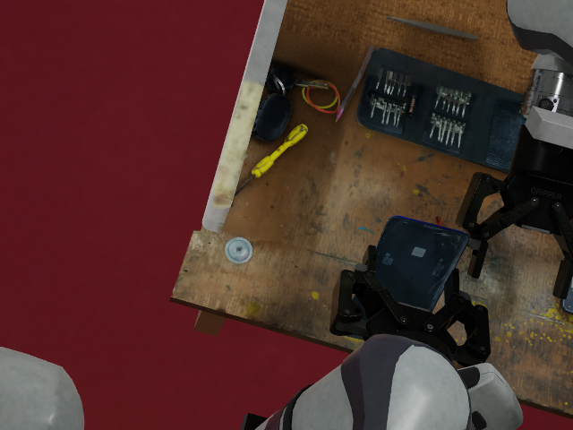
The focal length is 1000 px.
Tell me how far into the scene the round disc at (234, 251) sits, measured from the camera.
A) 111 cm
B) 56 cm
A
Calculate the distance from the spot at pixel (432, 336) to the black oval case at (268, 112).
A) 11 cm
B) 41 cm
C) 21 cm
B
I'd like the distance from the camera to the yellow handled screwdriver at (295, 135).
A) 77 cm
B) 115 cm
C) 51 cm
B
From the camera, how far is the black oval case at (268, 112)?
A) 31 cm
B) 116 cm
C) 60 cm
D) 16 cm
B
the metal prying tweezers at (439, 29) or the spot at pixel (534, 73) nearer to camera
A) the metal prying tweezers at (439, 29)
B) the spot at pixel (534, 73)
B
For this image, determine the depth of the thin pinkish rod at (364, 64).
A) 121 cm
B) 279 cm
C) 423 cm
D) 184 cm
A
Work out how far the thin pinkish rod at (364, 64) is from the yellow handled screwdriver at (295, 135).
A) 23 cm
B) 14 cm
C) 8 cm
B
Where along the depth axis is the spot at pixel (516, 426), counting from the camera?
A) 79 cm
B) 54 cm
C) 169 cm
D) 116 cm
A
